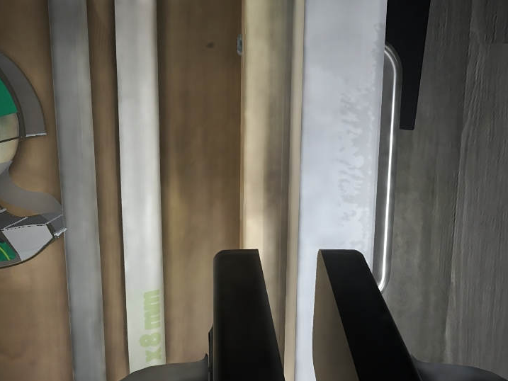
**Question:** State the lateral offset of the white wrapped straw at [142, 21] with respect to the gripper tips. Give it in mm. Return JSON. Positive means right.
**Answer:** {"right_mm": -46}

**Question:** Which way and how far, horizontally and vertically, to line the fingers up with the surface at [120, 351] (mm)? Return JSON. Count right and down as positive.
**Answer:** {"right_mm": -63, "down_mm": 100}

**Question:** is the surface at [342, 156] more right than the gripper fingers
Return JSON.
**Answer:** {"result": true}

